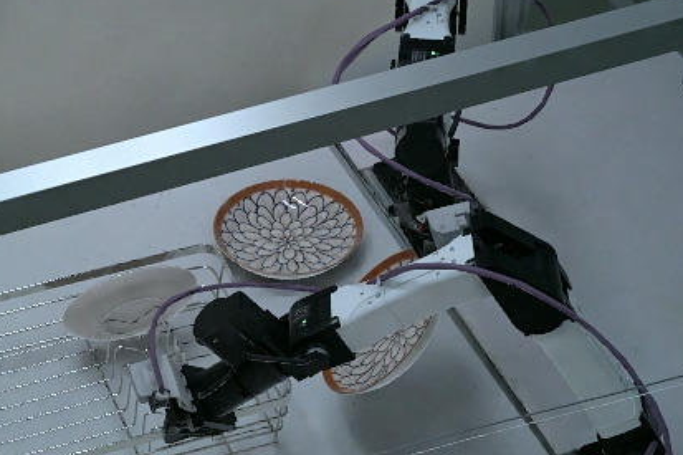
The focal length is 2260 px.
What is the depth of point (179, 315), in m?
3.007
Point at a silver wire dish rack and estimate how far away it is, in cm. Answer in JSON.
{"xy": [121, 445], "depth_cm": 267.0}
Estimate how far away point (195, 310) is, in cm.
301.3
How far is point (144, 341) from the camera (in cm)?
296.9
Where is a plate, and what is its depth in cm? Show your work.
Position in the image: (321, 230)
Opposite edges: (213, 229), (363, 229)
Span in pixels = 363 - 213 = 150 px
Actual span ≈ 20.4 cm
Depth = focal length * actual span / span in pixels = 2260 * 20.4 / 150 = 307.4 cm
